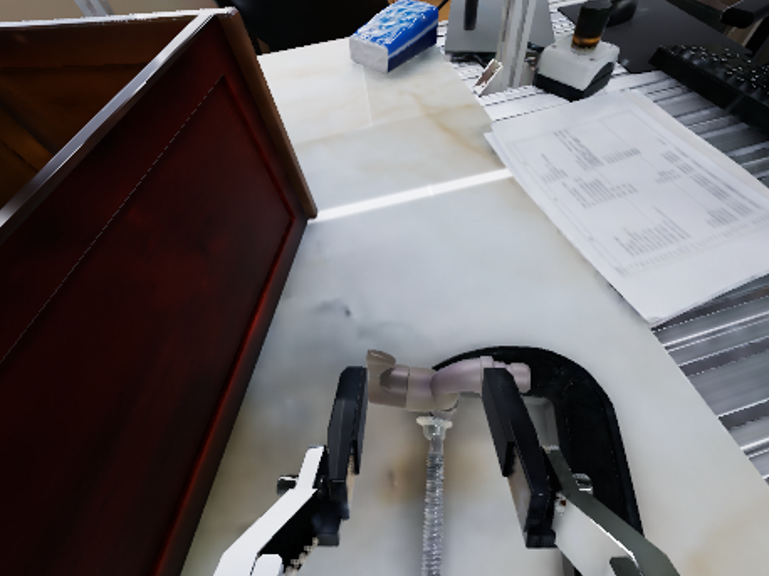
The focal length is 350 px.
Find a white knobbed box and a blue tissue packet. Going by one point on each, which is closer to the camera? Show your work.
White knobbed box: at (580, 56), depth ~ 45.7 cm
Blue tissue packet: at (368, 44), depth ~ 54.8 cm
Compare the depths: 45.7 < 54.8
Answer: white knobbed box
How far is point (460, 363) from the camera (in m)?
0.198
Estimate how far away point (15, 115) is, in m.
0.326
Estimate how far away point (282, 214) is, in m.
0.344
